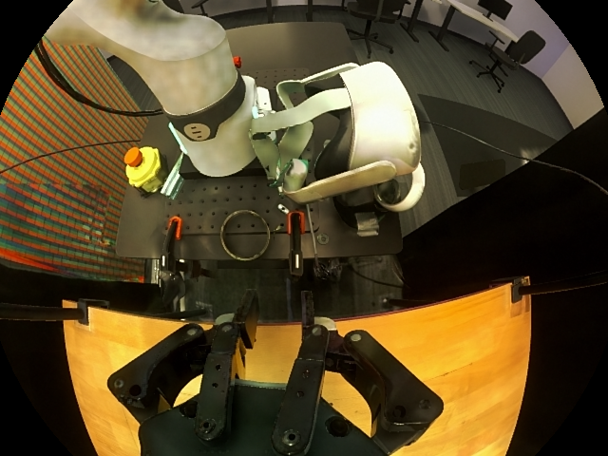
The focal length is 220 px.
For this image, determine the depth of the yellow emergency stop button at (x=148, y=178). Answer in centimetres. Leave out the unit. 36.8
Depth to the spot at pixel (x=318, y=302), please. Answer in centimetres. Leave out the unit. 115.5
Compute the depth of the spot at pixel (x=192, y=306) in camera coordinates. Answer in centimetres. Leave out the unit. 113.7
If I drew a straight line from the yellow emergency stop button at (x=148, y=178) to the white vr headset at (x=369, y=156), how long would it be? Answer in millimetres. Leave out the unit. 411
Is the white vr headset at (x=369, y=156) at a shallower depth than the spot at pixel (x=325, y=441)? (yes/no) no
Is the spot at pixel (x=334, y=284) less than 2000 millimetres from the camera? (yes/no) yes
